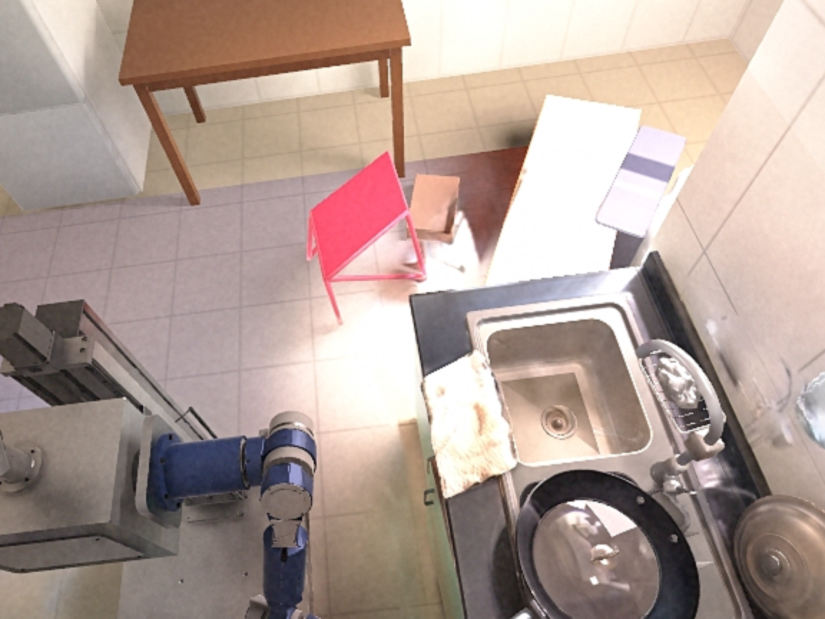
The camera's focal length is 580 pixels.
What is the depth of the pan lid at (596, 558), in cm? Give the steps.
Actual size: about 24.4 cm
Opposite edges: (532, 558), (657, 558)
Size in the image = 657 - 532 = 125 px
Depth = focal length * actual size / size in the image = 580 * 24.4 / 125 = 113.2 cm
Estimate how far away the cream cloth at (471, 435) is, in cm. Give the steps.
Actual size: about 29.0 cm
Opposite edges: (456, 361), (482, 482)
Size in the image = sqrt((482 - 456)^2 + (482 - 361)^2) = 124 px
Depth = focal length * actual size / size in the image = 580 * 29.0 / 124 = 135.6 cm
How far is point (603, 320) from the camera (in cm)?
144.0
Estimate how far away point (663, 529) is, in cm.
116.3
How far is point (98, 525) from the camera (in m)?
0.777
